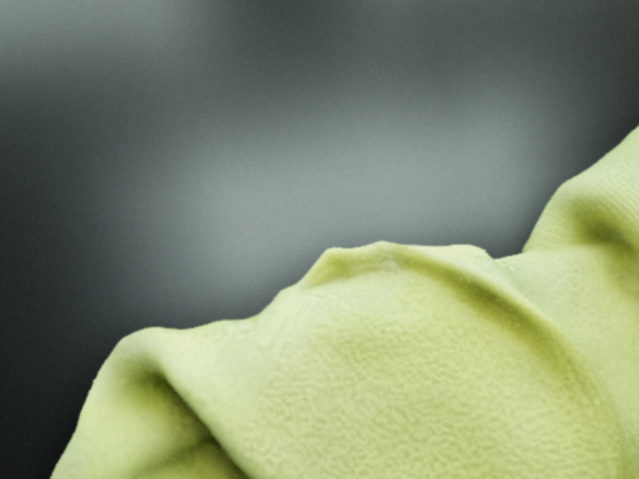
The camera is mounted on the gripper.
<question>I want to know how far the surface at <128, 361> is from the camera. Round it.</question>
<answer>17 cm</answer>
<question>Determine whether the surface at <170, 42> is positioned at a distance of less than 10 cm from the camera. Write 1 for yes and 0 for no.</question>
<answer>0</answer>
<question>Is the surface at <162, 385> further back in the scene than the surface at <311, 238>? Write 1 for yes and 0 for no.</question>
<answer>0</answer>
<question>I'm checking: the surface at <624, 184> further than 36 cm from the camera? Write 1 for yes and 0 for no.</question>
<answer>0</answer>
<question>Please tell me the depth of the surface at <384, 313> as seen from the camera. Round it.</question>
<answer>17 cm</answer>
<question>How far are the surface at <311, 238> and the surface at <384, 313> from each other? Round it.</question>
<answer>6 cm</answer>
<question>Where along the depth axis is the surface at <47, 269>, counting from the camera? Round it.</question>
<answer>22 cm</answer>
<question>What's the straight distance from the surface at <170, 42> over to the surface at <128, 361>? Round it.</question>
<answer>16 cm</answer>
